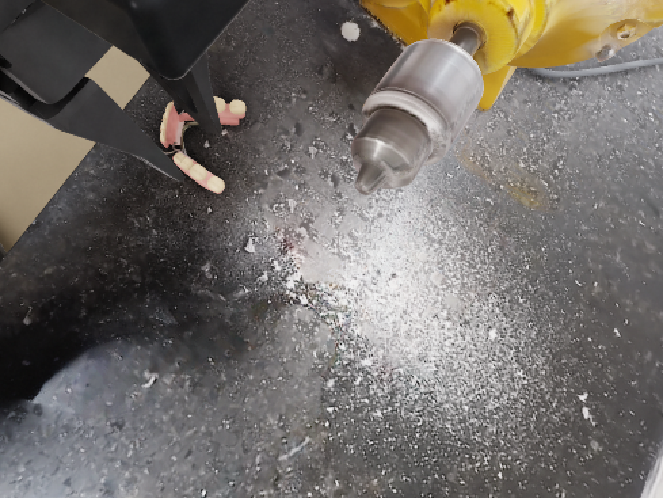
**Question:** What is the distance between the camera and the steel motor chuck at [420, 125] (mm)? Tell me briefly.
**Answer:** 147 mm or so.

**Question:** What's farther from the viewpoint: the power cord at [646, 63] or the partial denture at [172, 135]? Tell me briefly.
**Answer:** That's the power cord.

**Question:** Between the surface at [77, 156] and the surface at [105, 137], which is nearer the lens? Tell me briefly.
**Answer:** The surface at [105, 137].

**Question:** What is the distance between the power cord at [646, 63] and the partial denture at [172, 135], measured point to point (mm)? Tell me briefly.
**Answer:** roughly 407 mm

